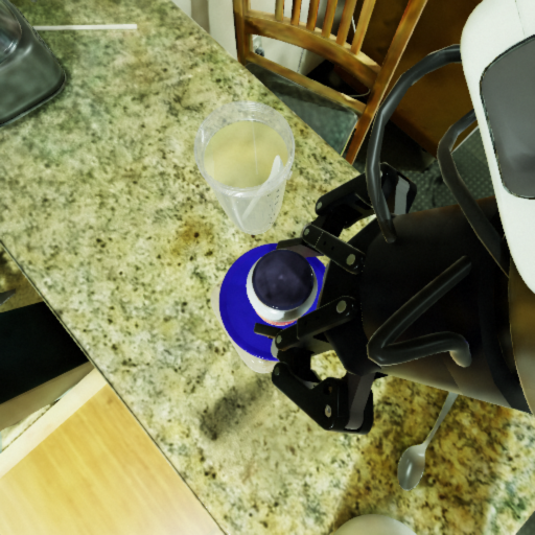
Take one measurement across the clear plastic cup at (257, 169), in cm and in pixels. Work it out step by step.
Actual size: about 13.5 cm
Edges: (219, 107), (281, 207)
Size in pixels = sqrt((281 - 219)^2 + (207 - 107)^2) = 118 px
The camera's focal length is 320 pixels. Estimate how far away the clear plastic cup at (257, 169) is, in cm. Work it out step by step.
Distance = focal length * actual size / size in pixels = 320 * 13.5 / 118 = 36.6 cm
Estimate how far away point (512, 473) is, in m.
0.427
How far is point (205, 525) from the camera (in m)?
0.498
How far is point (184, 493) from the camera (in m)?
0.507
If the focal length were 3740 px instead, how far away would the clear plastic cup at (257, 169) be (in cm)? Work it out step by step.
Distance = focal length * actual size / size in pixels = 3740 * 13.5 / 118 = 427.9 cm
